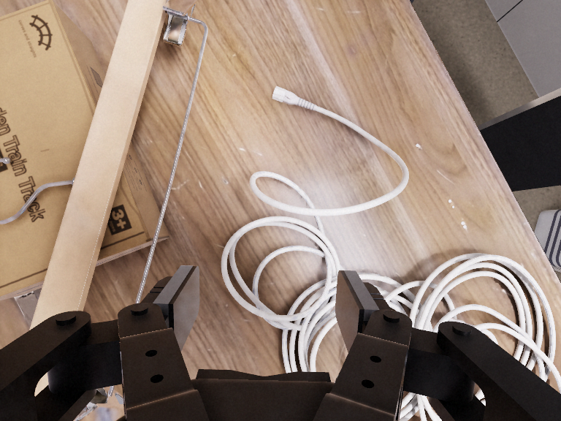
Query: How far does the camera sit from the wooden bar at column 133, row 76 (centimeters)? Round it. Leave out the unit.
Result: 27
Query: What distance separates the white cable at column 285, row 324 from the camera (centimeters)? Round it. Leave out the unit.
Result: 31
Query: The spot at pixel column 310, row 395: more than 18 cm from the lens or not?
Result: nope
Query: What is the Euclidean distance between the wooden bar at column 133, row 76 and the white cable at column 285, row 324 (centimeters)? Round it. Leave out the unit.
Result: 24
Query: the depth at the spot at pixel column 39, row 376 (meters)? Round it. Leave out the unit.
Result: 0.08
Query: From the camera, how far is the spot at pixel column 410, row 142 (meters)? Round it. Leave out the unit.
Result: 0.36
